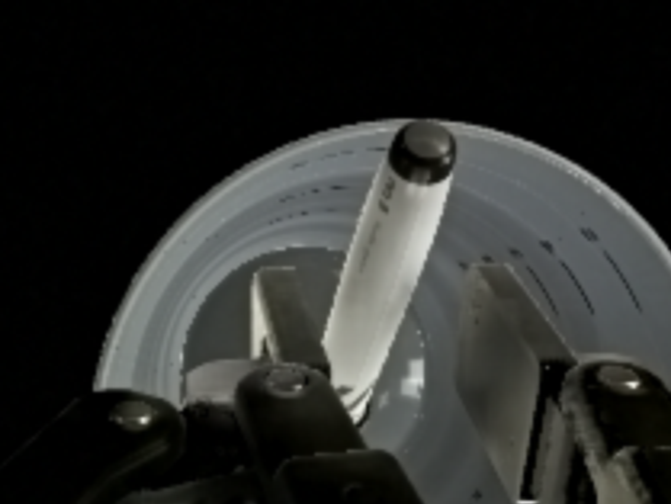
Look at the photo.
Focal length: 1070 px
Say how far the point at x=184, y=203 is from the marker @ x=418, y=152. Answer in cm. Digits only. 12.9
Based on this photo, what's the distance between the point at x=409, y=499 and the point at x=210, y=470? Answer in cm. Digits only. 3.0
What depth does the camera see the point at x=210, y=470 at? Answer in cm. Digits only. 12.0
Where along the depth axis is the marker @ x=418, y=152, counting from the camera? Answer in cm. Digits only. 14.5
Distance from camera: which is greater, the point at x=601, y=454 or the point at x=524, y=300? point at x=524, y=300
